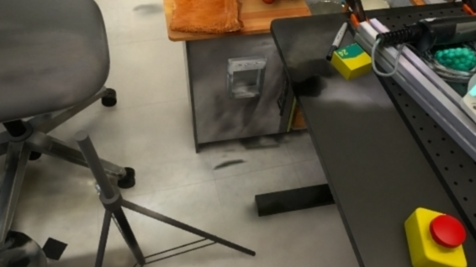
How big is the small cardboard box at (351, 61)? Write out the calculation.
Physical size ~ 6.2 cm
Endpoints: (336, 67), (368, 55)
Apparent size = sqrt((368 - 336)**2 + (67 - 55)**2) = 34 px
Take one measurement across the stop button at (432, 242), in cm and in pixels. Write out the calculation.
Physical size ~ 7.3 cm
Endpoints: (407, 244), (462, 241)
Apparent size = sqrt((462 - 407)**2 + (244 - 241)**2) = 55 px
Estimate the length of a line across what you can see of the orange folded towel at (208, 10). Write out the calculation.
Physical size ~ 17.5 cm
Endpoints: (172, 11), (238, 10)
Apparent size = sqrt((238 - 172)**2 + (11 - 10)**2) = 66 px
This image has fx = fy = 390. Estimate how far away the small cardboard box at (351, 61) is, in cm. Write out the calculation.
Distance = focal length * physical size / apparent size = 390 * 6.2 / 34 = 71.1 cm
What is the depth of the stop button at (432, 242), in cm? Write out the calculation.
Distance = focal length * physical size / apparent size = 390 * 7.3 / 55 = 51.8 cm
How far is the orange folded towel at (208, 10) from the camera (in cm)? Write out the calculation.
Distance = focal length * physical size / apparent size = 390 * 17.5 / 66 = 103.4 cm
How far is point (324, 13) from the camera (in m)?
1.224
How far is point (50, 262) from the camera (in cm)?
117.5
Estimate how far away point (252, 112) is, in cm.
132.3
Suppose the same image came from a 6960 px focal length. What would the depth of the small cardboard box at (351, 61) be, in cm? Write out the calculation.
Distance = focal length * physical size / apparent size = 6960 * 6.2 / 34 = 1269.2 cm
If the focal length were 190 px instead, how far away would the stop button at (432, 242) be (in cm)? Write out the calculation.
Distance = focal length * physical size / apparent size = 190 * 7.3 / 55 = 25.2 cm
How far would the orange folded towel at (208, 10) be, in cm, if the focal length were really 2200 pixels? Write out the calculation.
Distance = focal length * physical size / apparent size = 2200 * 17.5 / 66 = 583.3 cm
